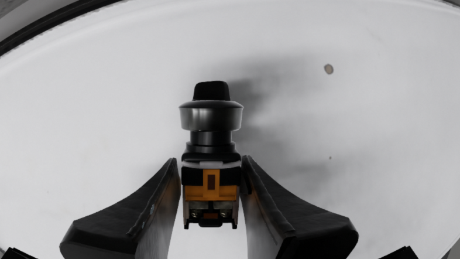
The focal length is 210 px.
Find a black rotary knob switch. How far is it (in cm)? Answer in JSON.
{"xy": [215, 205], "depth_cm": 9.6}
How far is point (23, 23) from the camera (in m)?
0.138
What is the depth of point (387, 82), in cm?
14.5
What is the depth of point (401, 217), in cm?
14.6
